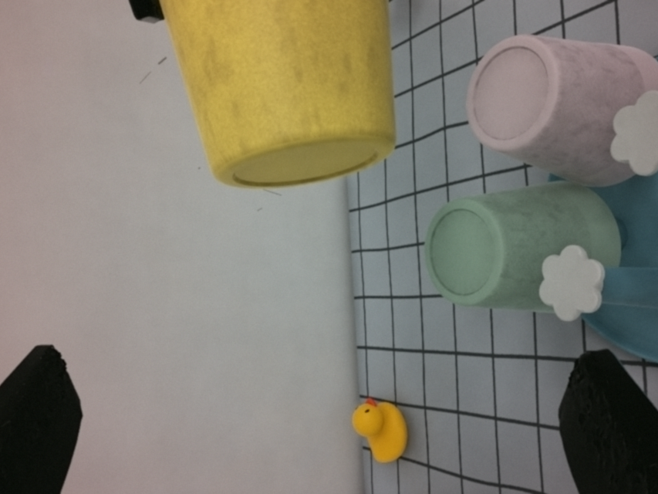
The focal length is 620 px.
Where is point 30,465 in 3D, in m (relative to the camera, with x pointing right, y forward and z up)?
(-0.053, 0.111, -0.039)

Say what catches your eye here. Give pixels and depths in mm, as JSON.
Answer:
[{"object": "yellow rubber duck", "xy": [377, 427], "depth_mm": 533}]

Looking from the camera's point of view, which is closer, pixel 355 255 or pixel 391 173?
pixel 391 173

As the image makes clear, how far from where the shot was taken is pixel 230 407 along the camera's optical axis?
1.745 ft

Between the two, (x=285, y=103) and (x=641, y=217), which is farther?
(x=641, y=217)

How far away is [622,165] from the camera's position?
1.029ft

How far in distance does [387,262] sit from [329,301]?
73 millimetres

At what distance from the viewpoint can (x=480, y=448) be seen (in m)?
0.476

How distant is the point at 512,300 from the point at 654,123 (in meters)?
0.109

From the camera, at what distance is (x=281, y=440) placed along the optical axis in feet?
1.820

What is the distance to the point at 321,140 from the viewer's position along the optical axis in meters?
0.159

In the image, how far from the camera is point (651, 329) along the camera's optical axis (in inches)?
14.42

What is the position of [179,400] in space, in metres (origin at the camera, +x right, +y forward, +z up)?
(-0.122, 0.508, -0.125)

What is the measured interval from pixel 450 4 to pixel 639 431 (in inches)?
19.11

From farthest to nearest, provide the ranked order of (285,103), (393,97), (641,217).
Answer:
1. (641,217)
2. (393,97)
3. (285,103)

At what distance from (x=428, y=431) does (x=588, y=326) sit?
18.1 centimetres

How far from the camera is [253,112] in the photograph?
15.9cm

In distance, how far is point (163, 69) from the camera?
544 millimetres
